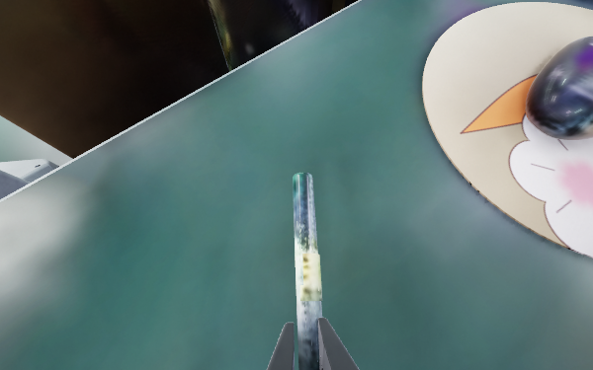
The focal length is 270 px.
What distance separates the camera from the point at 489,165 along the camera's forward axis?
0.181m

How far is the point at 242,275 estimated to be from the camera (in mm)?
157

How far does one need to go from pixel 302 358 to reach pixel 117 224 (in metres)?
0.140

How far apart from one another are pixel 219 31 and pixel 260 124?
37.49 inches

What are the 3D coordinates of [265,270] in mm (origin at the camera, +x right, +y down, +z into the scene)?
(-19, 49, 158)

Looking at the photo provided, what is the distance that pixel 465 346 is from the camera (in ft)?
0.477

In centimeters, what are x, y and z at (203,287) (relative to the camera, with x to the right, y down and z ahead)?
(-5.4, 5.8, 15.5)

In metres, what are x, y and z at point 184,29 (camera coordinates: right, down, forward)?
(-0.307, -0.426, 0.706)

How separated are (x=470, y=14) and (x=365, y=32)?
0.327 feet

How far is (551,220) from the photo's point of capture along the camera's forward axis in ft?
0.549

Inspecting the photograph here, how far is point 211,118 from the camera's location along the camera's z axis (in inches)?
7.77

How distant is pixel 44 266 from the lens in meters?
0.158

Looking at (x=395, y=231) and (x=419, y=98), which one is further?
(x=419, y=98)

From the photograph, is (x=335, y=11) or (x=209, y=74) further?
(x=335, y=11)

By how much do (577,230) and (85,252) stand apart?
294 millimetres

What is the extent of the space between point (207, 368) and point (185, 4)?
80.0cm

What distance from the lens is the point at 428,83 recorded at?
20.7 centimetres

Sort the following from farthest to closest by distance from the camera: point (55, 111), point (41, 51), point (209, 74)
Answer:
point (209, 74), point (55, 111), point (41, 51)

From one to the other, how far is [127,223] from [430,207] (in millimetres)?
190

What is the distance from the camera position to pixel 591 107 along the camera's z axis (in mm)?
166

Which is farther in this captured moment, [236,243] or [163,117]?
[163,117]

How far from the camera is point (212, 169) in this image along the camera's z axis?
182mm

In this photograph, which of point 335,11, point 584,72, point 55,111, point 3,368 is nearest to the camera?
point 3,368
